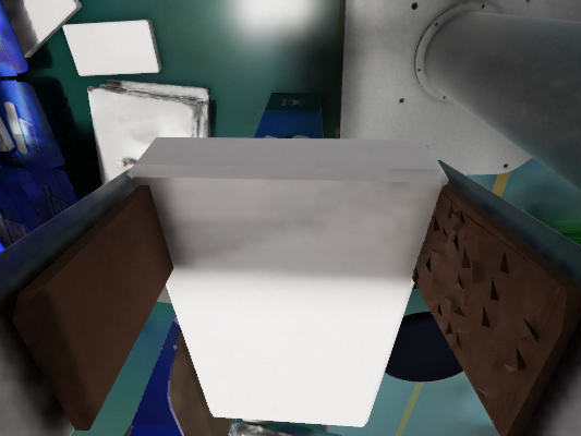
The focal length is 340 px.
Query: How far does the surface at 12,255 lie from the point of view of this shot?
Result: About 4.1 centimetres.
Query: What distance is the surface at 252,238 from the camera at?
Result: About 7.7 centimetres.
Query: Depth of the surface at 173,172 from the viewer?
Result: About 6.8 centimetres.
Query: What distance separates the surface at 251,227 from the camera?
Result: About 7.5 centimetres.
